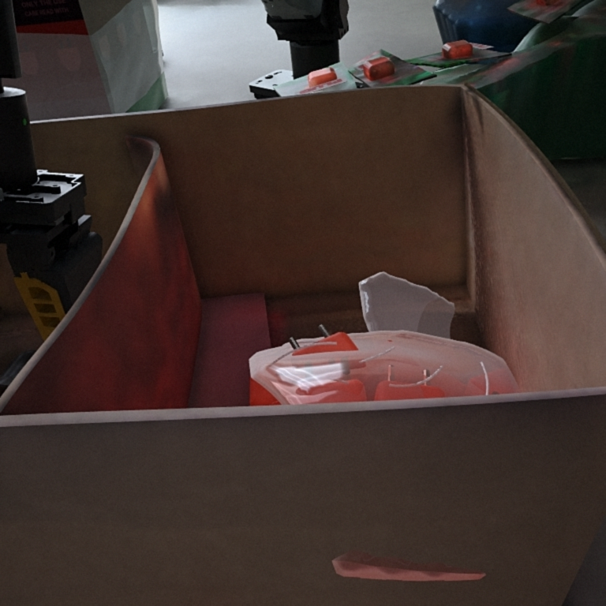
closest to cam between the spot at (25, 136) and the spot at (239, 237)?
the spot at (25, 136)
closest to cam between the spot at (228, 301) and the spot at (381, 9)?
the spot at (228, 301)
closest to cam between the spot at (72, 211) and the spot at (351, 162)?
the spot at (72, 211)
